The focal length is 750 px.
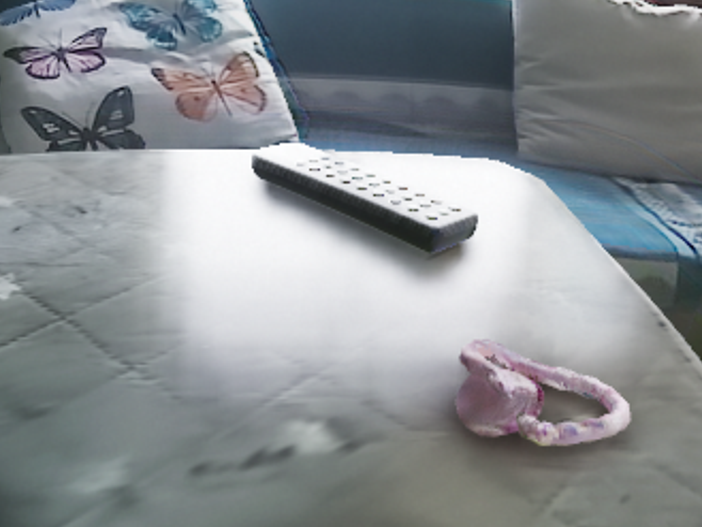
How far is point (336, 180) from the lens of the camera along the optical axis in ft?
1.438

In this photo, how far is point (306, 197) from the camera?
0.451 m

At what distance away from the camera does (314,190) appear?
44.1 cm

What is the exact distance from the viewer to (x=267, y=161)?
0.464 metres

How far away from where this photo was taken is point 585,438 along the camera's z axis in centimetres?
25.4

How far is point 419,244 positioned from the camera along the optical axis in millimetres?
396
